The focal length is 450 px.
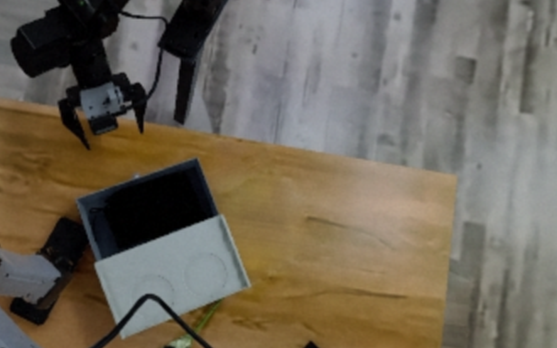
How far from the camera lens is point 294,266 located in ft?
2.971

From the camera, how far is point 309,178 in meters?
0.945

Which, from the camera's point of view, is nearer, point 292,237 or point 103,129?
point 103,129

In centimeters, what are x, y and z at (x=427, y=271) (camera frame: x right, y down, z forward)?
(30.3, 20.5, 97.8)

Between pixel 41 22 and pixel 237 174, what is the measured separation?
44.8 cm

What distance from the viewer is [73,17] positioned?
2.020ft

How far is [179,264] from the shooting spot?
775mm

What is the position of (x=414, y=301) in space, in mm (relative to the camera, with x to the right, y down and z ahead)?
(274, 265, 959)

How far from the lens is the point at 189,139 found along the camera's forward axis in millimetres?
894

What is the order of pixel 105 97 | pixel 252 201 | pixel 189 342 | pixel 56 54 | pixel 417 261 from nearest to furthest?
pixel 56 54 < pixel 105 97 < pixel 189 342 < pixel 252 201 < pixel 417 261

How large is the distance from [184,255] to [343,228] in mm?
341

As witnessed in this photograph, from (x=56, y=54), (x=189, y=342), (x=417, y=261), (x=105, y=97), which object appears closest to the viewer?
(x=56, y=54)

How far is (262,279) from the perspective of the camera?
884 mm

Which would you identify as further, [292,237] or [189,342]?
[292,237]

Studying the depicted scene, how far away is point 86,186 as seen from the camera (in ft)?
2.706

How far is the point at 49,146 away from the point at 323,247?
22.70 inches

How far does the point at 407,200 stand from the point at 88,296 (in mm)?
675

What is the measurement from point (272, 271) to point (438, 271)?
351 millimetres

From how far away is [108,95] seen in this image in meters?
0.635

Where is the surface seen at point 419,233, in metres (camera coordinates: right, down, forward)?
(0.287, 0.128, 0.987)

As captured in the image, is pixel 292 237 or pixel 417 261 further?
pixel 417 261

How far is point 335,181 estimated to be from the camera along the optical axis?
95.8 centimetres

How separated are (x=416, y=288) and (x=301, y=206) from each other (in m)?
0.292
